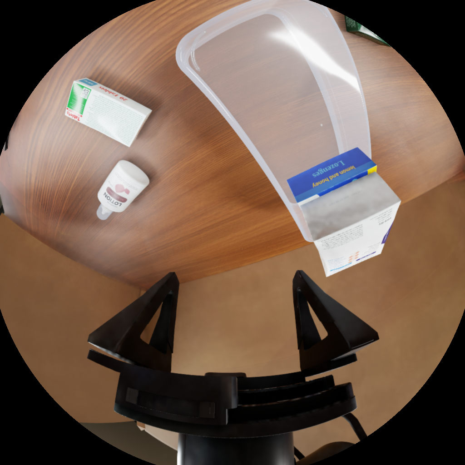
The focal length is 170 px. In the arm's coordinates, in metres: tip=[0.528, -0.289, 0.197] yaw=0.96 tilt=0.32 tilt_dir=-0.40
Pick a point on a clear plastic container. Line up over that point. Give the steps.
Clear plastic container: at (249, 50)
Where the gripper would land: (225, 157)
Gap right in the picture ≈ 0.014 m
Gap up in the picture ≈ 0.139 m
Picture right, in the arm's axes = (cos(yaw), sin(yaw)) = (cos(0.96), sin(0.96)) = (0.574, 0.819)
Picture up, in the arm's axes = (-sin(yaw), cos(yaw)) = (-0.819, 0.574)
Move = gap right × picture right + gap up × picture up = 0.014 × (0.574, 0.819) + 0.139 × (-0.819, 0.574) = (-0.106, 0.091) m
New position = tip + move = (0.528, -0.289) + (-0.106, 0.091) = (0.422, -0.198) m
Distance to move = √((-0.106)² + 0.091²) = 0.140 m
Lined up to begin with (within 0.02 m)? 0.140 ≥ 0.02, so no
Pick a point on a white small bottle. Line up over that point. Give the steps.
White small bottle: at (131, 178)
Where the gripper would land: (225, 157)
Gap right in the picture ≈ -0.138 m
Gap up in the picture ≈ 0.001 m
Picture right, in the arm's axes = (cos(yaw), sin(yaw)) = (cos(0.96), sin(0.96)) = (0.574, 0.819)
Picture up, in the arm's axes = (-sin(yaw), cos(yaw)) = (-0.819, 0.574)
Move = gap right × picture right + gap up × picture up = -0.138 × (0.574, 0.819) + 0.001 × (-0.819, 0.574) = (-0.080, -0.112) m
New position = tip + move = (0.528, -0.289) + (-0.080, -0.112) = (0.448, -0.401) m
Distance to move = √((-0.080)² + (-0.112)²) = 0.138 m
Lined up to begin with (within 0.02 m)? 0.138 ≥ 0.02, so no
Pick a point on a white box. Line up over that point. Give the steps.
White box: at (97, 108)
Where the gripper would land: (225, 157)
Gap right in the picture ≈ -0.149 m
Gap up in the picture ≈ 0.114 m
Picture right, in the arm's axes = (cos(yaw), sin(yaw)) = (cos(0.96), sin(0.96)) = (0.574, 0.819)
Picture up, in the arm's axes = (-sin(yaw), cos(yaw)) = (-0.819, 0.574)
Move = gap right × picture right + gap up × picture up = -0.149 × (0.574, 0.819) + 0.114 × (-0.819, 0.574) = (-0.179, -0.057) m
New position = tip + move = (0.528, -0.289) + (-0.179, -0.057) = (0.349, -0.346) m
Distance to move = √((-0.179)² + (-0.057)²) = 0.188 m
Lined up to begin with (within 0.02 m)? 0.188 ≥ 0.02, so no
